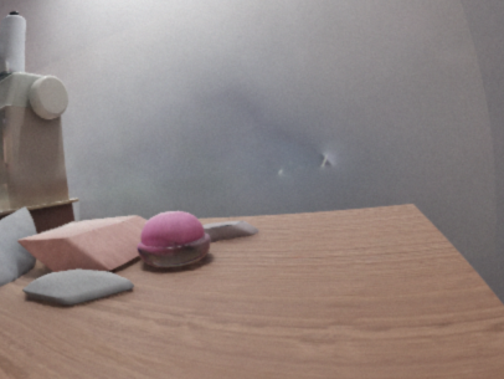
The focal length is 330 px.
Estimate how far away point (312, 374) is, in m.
0.10
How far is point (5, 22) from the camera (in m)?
0.43
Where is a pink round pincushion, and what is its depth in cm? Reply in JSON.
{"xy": [159, 250], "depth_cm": 26.3}
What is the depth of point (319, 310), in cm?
15.3
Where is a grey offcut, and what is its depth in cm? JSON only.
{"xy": [107, 282], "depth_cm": 21.9}
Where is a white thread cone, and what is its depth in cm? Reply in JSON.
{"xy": [9, 55], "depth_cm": 43.1}
